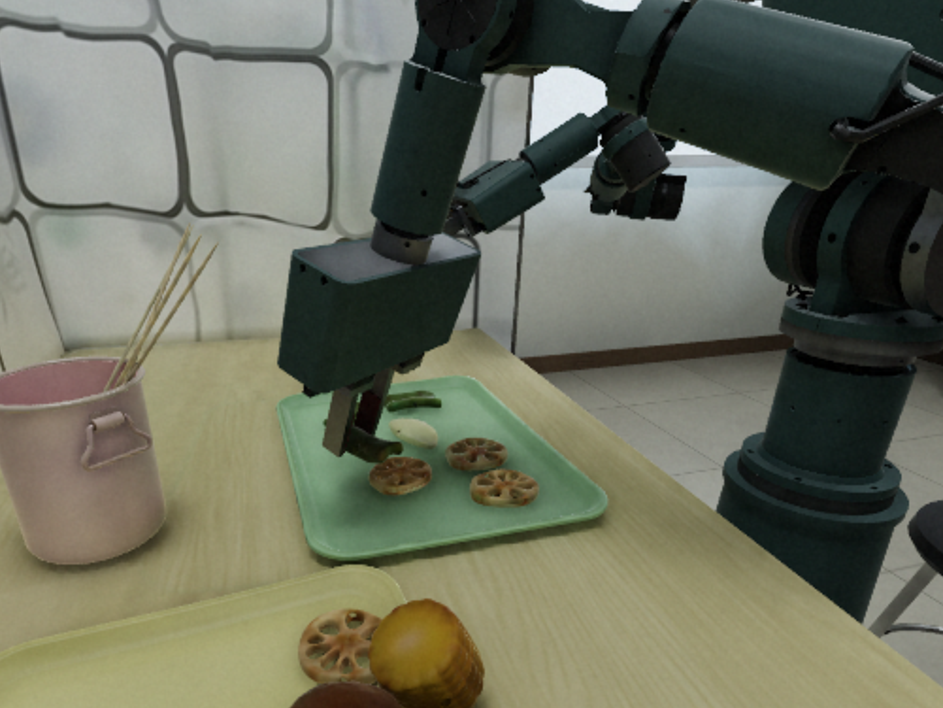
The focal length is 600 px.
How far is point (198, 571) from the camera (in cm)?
38.5
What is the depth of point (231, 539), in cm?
41.8
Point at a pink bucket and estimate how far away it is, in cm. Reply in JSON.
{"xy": [74, 506], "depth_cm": 36.8}
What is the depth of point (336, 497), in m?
0.463
